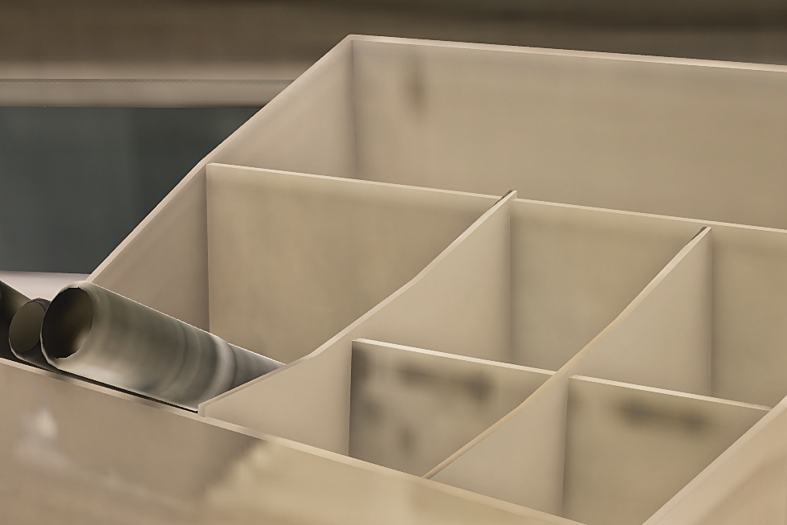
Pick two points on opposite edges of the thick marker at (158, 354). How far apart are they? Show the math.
Physical span: about 1.8 cm
Edges: (142, 394), (174, 318)
Span in the image = sqrt((174 - 142)^2 + (394 - 318)^2) = 82 px
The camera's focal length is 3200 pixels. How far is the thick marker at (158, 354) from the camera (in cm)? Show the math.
Depth = focal length * physical span / span in the image = 3200 * 1.8 / 82 = 70.2 cm
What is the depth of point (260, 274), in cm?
79.4
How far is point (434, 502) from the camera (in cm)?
62.7
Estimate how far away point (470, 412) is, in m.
0.68
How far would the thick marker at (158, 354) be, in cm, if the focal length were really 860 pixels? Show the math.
Depth = focal length * physical span / span in the image = 860 * 1.8 / 82 = 18.9 cm
